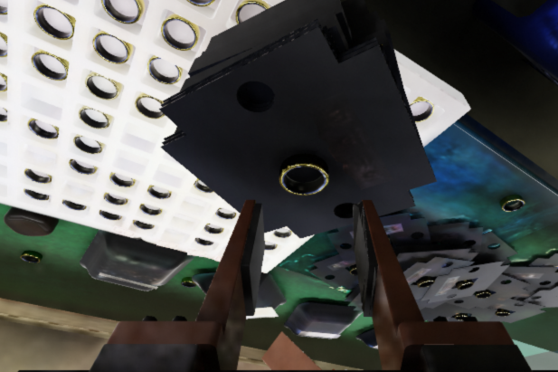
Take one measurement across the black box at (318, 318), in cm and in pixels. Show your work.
Actual size ≈ 11.5 cm
Edge pixels: (289, 316), (352, 322)
Size in the image = √((352 − 289)² + (322 − 316)²) = 63 px
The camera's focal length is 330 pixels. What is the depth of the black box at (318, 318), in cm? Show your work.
Depth = focal length × actual size / size in the image = 330 × 11.5 / 63 = 60.2 cm
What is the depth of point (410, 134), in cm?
14.4
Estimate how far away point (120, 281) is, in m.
0.44
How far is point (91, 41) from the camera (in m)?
0.22
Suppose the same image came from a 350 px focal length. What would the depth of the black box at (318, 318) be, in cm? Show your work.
Depth = focal length × actual size / size in the image = 350 × 11.5 / 63 = 63.9 cm
